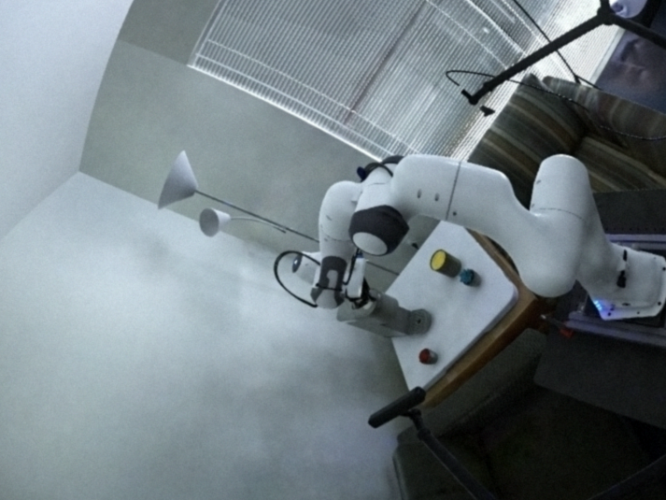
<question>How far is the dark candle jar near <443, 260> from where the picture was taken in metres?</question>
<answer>I'd say 1.26 m.</answer>
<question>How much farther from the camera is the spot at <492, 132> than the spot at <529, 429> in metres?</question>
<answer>0.34 m behind.</answer>
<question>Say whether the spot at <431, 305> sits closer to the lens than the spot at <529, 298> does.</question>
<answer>No</answer>
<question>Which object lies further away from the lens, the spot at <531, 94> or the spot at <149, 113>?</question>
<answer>The spot at <149, 113> sits farther back.</answer>
